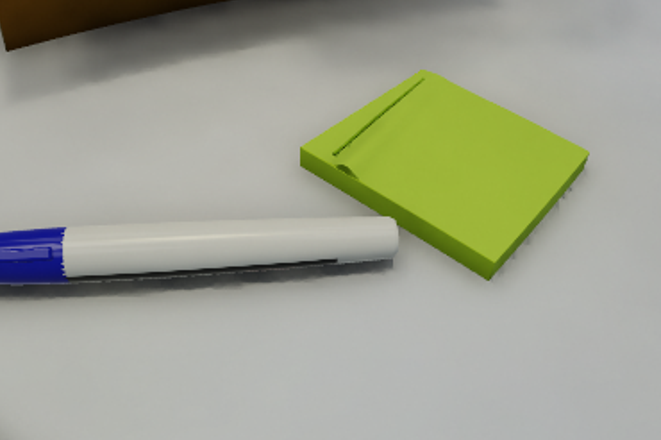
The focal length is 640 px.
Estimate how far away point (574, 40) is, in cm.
29.6
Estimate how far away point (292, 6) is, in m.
0.316
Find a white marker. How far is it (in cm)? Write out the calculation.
Location: (251, 236)
Opposite edges: (62, 255), (398, 239)
Size in the image = √((398 - 62)² + (255 - 239)²) = 336 px
Real size ≈ 9.5 cm
Depth = focal length · real size / size in the image = 640 · 9.5 / 336 = 18.1 cm
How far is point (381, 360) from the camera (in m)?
0.165
